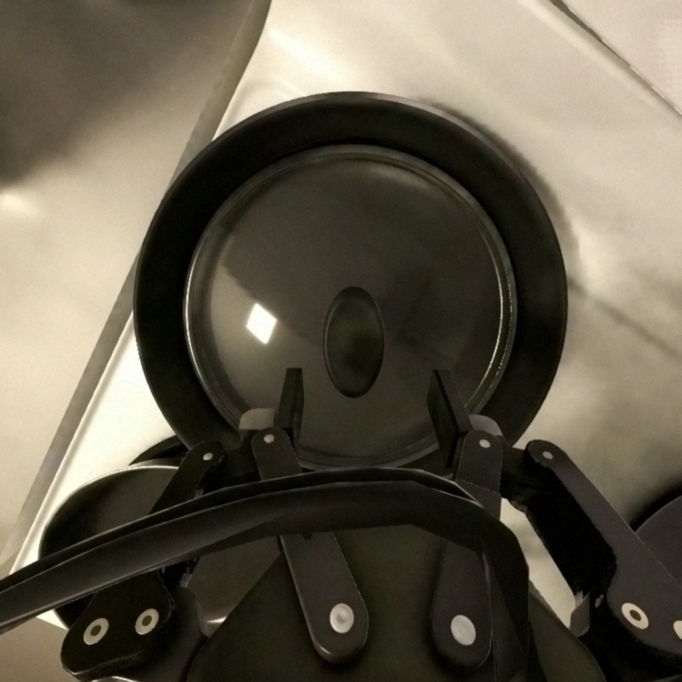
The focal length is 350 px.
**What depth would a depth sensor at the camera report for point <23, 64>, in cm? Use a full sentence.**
The depth of point <23, 64> is 22.6 centimetres.

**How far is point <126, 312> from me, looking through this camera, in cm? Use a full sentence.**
The camera is separated from point <126, 312> by 28.6 centimetres.

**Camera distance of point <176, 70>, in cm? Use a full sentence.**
Along the camera's viewing axis, point <176, 70> is 22.7 centimetres out.

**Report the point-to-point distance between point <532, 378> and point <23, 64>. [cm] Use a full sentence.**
The direct distance between point <532, 378> and point <23, 64> works out to 39.3 centimetres.

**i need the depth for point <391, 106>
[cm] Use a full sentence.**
Point <391, 106> appears at a camera distance of 19.0 centimetres.

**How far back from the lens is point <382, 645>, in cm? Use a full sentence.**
The distance between the lens and point <382, 645> is 7.3 centimetres.

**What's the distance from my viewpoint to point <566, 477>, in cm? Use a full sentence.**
Point <566, 477> appears at a camera distance of 10.4 centimetres.

